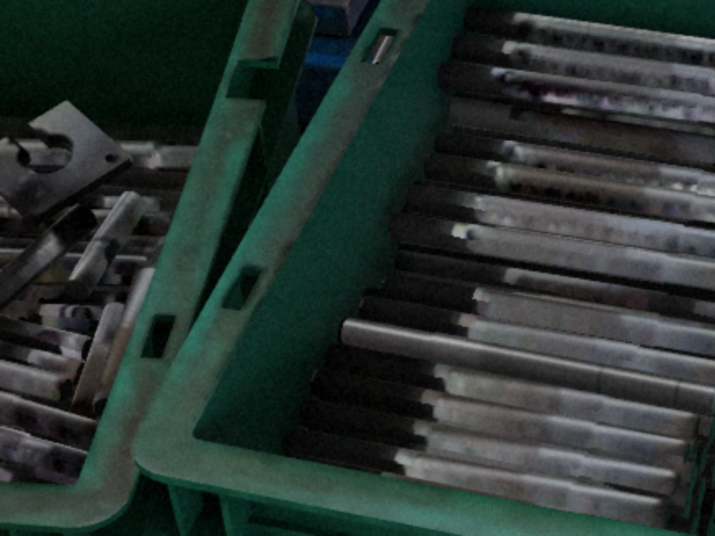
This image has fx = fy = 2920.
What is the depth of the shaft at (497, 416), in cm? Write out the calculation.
Actual size ≈ 13.8 cm
Endpoints: (311, 382), (690, 452)
Size in pixels = √((690 - 311)² + (452 - 382)²) = 385 px
Distance = focal length × actual size / size in pixels = 2920 × 13.8 / 385 = 104.7 cm
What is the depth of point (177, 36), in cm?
116.4
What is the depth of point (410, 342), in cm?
103.6
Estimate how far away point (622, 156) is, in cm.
111.1
